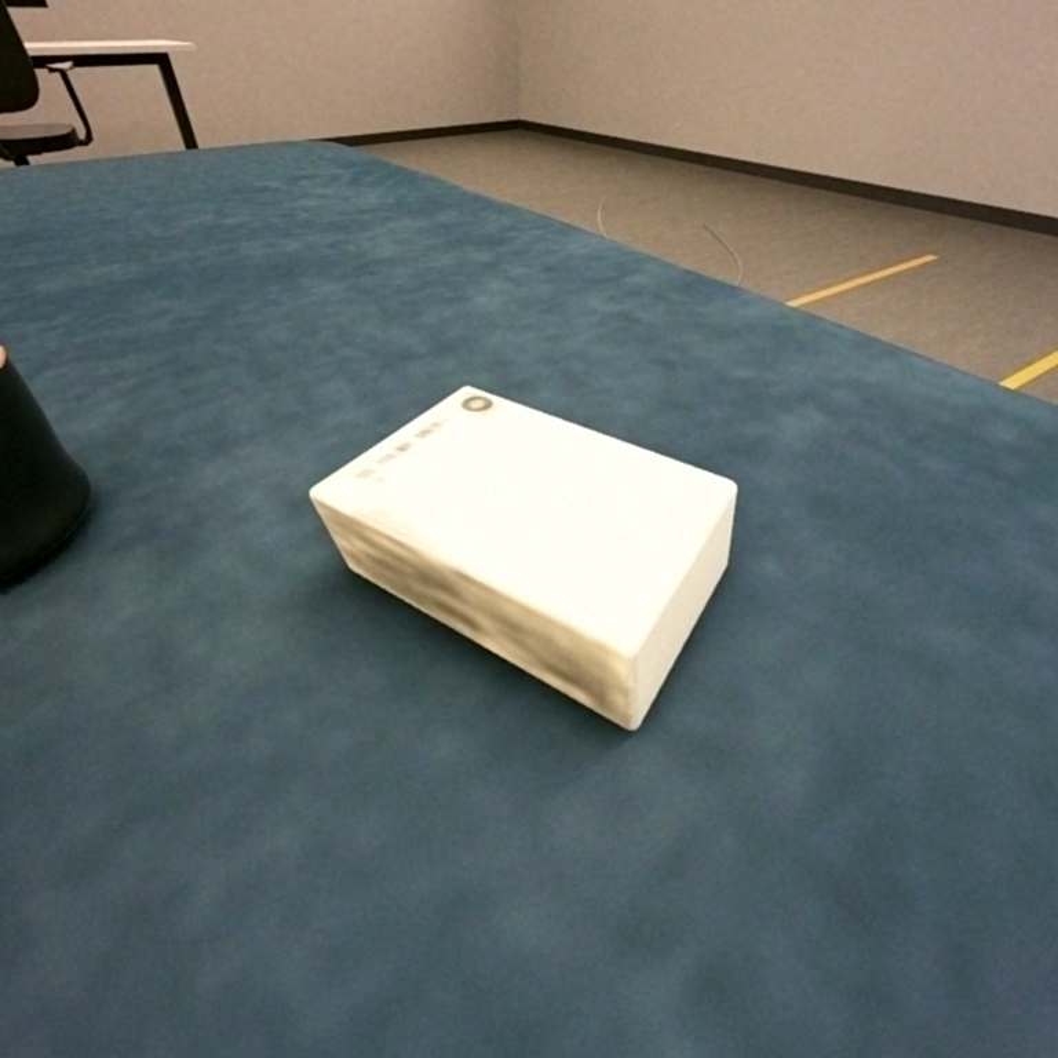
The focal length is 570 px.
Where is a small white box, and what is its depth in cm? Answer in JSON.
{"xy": [590, 542], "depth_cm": 10.2}
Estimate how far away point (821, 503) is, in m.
0.150
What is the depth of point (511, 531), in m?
0.104
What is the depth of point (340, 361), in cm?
21.2
